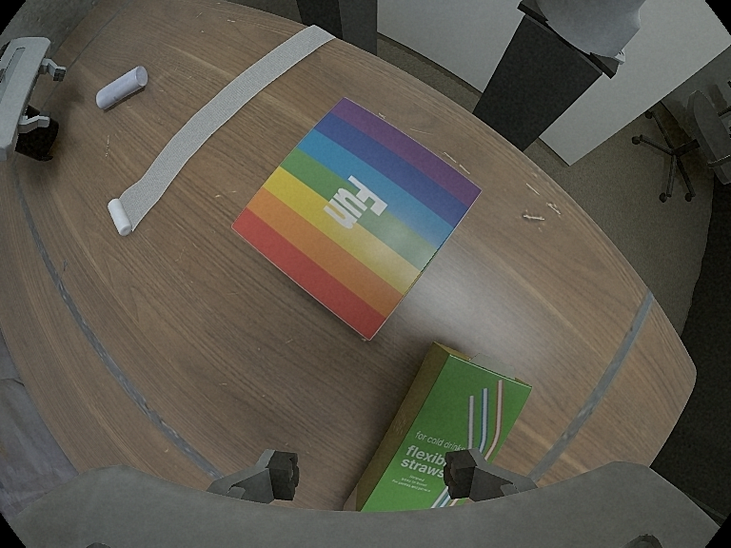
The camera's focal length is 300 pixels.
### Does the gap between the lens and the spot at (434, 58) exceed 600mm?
Yes

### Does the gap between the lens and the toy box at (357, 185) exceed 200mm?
No

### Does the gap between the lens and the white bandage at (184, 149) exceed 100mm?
Yes

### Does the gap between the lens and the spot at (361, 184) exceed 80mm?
Yes

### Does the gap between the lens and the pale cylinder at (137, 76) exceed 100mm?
Yes

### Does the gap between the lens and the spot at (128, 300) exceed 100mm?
Yes

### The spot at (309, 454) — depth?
247mm.

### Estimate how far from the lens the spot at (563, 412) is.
It's 242mm away.

